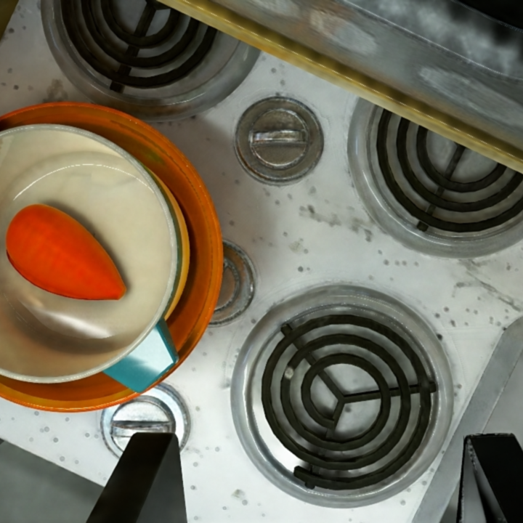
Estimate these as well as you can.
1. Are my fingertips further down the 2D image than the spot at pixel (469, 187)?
Yes.
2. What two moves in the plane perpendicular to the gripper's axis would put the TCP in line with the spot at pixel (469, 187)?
To center the spot at pixel (469, 187) on the tool axis, the gripper moves 8.4 centimeters right and 1.5 centimeters down.
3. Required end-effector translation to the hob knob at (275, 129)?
Shift 2.9 centimeters left, 1.6 centimeters up and 29.1 centimeters forward.
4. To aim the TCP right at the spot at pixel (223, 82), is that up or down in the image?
It's up.
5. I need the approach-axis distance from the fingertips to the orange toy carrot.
23.1 centimeters from the fingertips.
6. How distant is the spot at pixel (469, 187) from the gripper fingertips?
It's 28.7 centimeters.
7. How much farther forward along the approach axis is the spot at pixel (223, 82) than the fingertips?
30.3 centimeters more.
